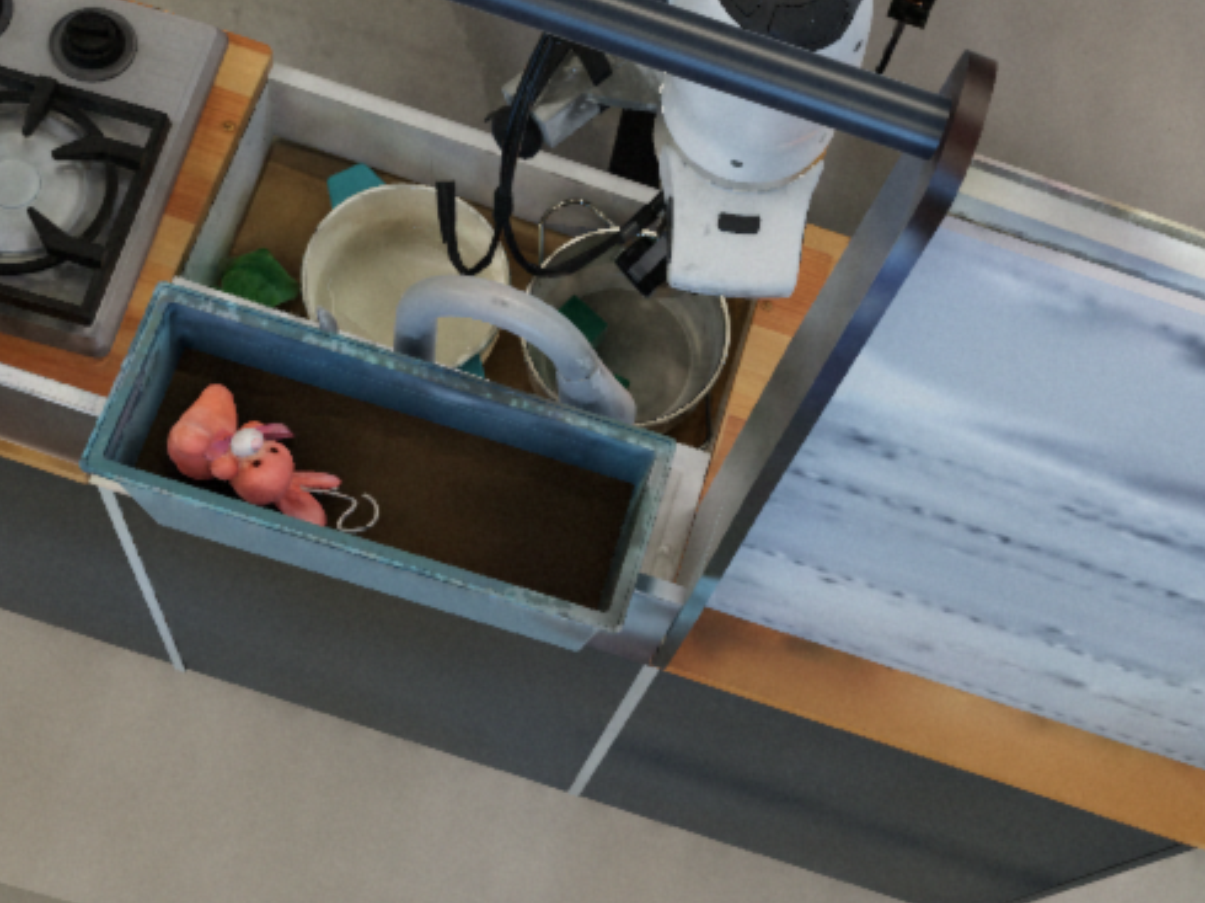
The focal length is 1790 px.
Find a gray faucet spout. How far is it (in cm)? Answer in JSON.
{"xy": [421, 321], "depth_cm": 83.7}
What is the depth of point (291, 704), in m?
1.532
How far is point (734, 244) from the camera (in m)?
0.875
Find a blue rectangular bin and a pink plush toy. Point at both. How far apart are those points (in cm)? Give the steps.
Blue rectangular bin: pixel (468, 478), depth ≈ 87.5 cm
Pink plush toy: pixel (205, 453), depth ≈ 82.9 cm
Difference across the image ≈ 11.8 cm
Depth difference = 87.5 − 82.9 = 4.6 cm
Total distance = √(difference across the image² + depth difference²) = √(11.8² + 4.6²) = 12.7 cm
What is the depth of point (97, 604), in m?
1.343
